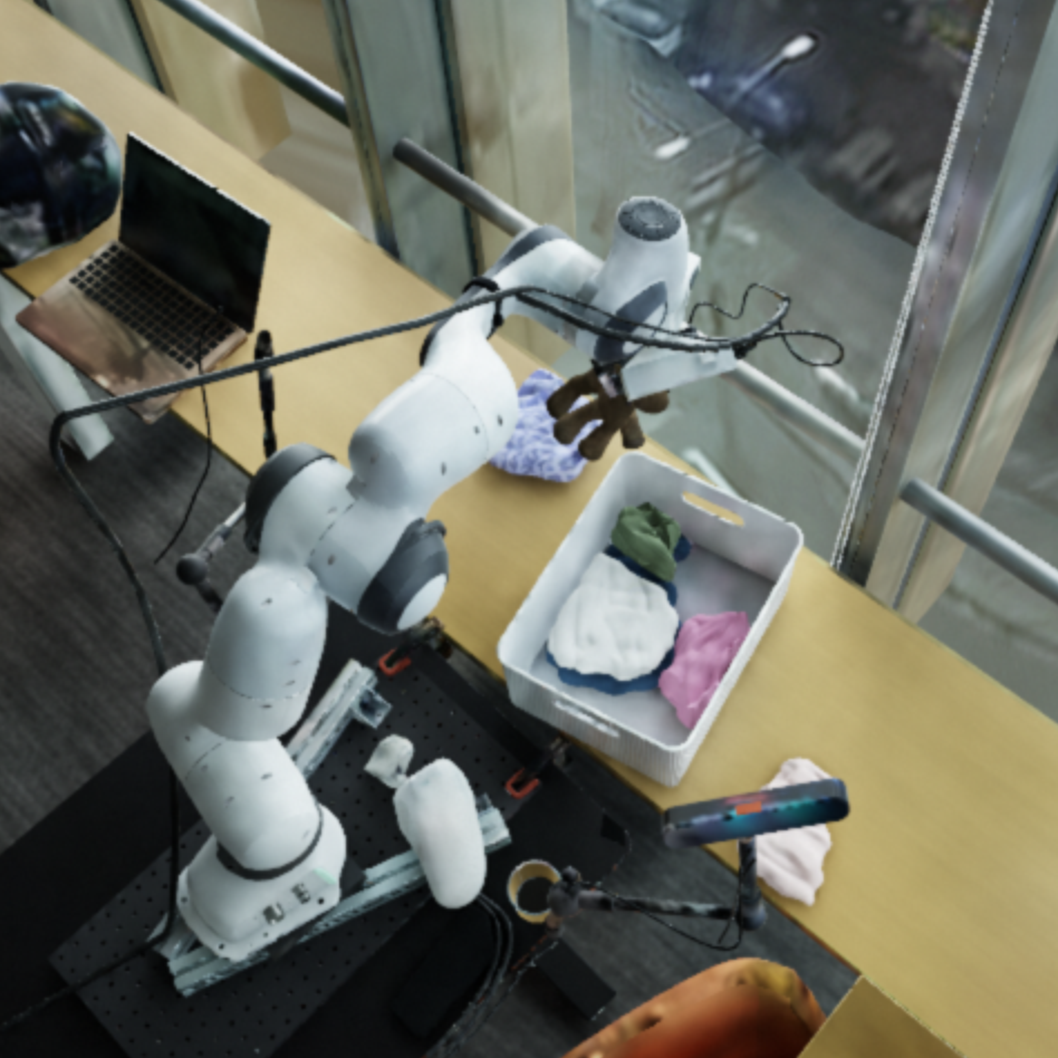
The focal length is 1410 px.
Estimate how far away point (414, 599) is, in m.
1.334
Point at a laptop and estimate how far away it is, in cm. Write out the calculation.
Location: (106, 326)
Opposite edges: (94, 383), (218, 189)
Apparent size = sqrt((218 - 94)^2 + (383 - 189)^2) = 230 px
Real size: about 37.3 cm
Distance = focal length * real size / apparent size = 1410 * 37.3 / 230 = 228.7 cm
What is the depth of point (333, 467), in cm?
137.2
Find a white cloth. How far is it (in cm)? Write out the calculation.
Location: (632, 632)
Opposite edges: (567, 599), (662, 659)
Apparent size = sqrt((662 - 567)^2 + (659 - 599)^2) = 112 px
Real size: about 16.4 cm
Distance = focal length * real size / apparent size = 1410 * 16.4 / 112 = 206.5 cm
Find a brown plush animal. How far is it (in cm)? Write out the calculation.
Location: (563, 405)
Opposite edges: (547, 399), (642, 431)
Apparent size = sqrt((642 - 547)^2 + (431 - 399)^2) = 100 px
Real size: about 13.9 cm
Distance = focal length * real size / apparent size = 1410 * 13.9 / 100 = 196.0 cm
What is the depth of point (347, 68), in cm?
214.4
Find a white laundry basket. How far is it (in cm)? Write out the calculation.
Location: (746, 554)
Opposite edges: (575, 736), (716, 486)
Apparent size = sqrt((716 - 575)^2 + (736 - 486)^2) = 287 px
Real size: about 40.4 cm
Distance = focal length * real size / apparent size = 1410 * 40.4 / 287 = 198.5 cm
